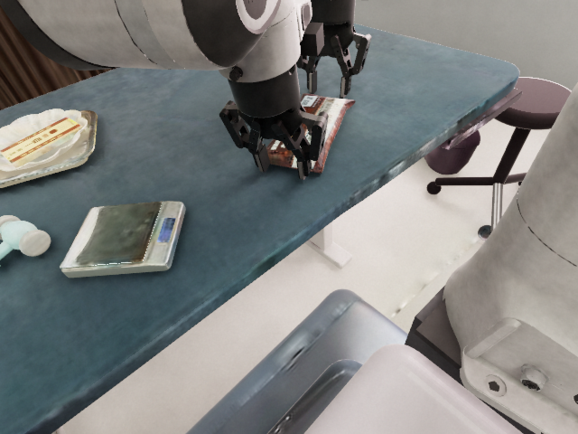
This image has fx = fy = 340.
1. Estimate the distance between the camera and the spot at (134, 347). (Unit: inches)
13.2
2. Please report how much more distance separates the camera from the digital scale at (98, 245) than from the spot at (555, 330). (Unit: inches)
7.3
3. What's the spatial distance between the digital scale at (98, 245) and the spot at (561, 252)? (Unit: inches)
17.4
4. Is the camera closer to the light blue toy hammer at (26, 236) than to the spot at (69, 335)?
No
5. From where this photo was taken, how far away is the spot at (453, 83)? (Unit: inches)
24.8
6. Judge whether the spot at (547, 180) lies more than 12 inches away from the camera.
No
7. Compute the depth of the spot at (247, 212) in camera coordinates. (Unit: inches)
17.7
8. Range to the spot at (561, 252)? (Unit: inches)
7.9
